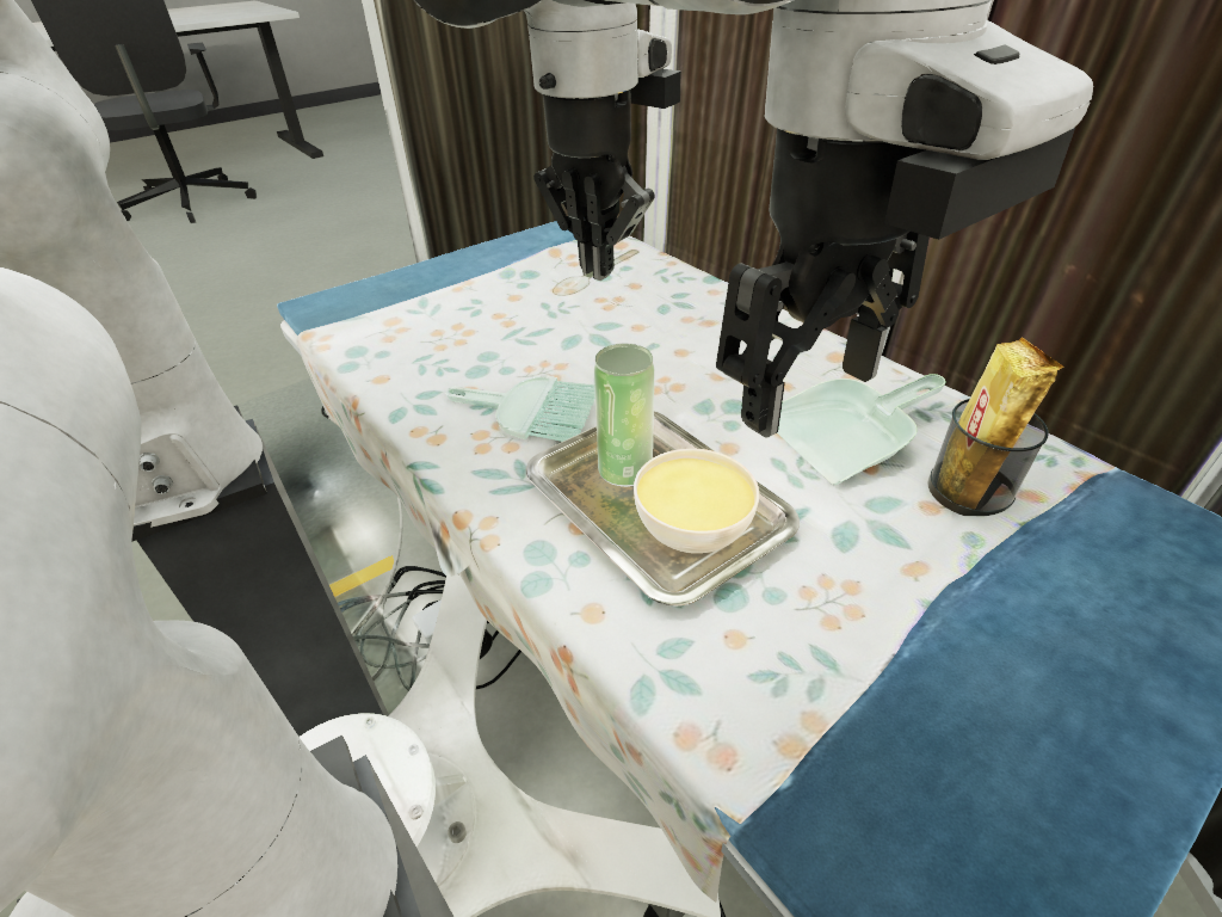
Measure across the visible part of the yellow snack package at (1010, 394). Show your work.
Actual span ≈ 5.6 cm
Edges: (982, 377), (1035, 410)
Apparent span = sqrt((1035 - 982)^2 + (410 - 377)^2) = 62 px
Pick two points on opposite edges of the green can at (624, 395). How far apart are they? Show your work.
Actual span ≈ 14.8 cm
Edges: (624, 342), (624, 485)
Apparent span = 485 - 342 = 143 px
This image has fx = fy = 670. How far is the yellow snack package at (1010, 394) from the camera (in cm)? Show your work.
Depth = focal length * actual span / apparent span = 670 * 5.6 / 62 = 60.5 cm
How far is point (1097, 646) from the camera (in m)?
0.558
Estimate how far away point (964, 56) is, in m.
0.257
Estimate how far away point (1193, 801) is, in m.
0.463
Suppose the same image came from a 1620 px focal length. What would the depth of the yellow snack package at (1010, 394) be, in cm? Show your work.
Depth = focal length * actual span / apparent span = 1620 * 5.6 / 62 = 146.3 cm
